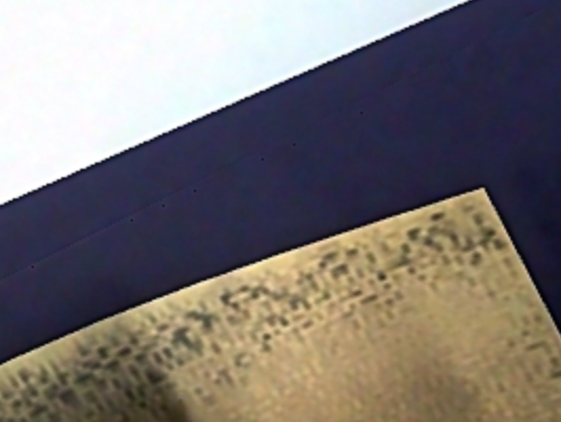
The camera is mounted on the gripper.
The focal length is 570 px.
**please estimate depth for the spot at pixel column 91, row 53
Round it.**
5in

**How far off is the spot at pixel column 233, row 237 from the spot at pixel column 488, row 279? Round it.**
2in

**Please compute the straight-line distance between the spot at pixel column 91, row 53 and the spot at pixel column 302, row 351. Round it.**
3in

**How far apart are the spot at pixel column 450, row 292 and the spot at pixel column 195, row 218 in real space, point to point? Round it.**
2in

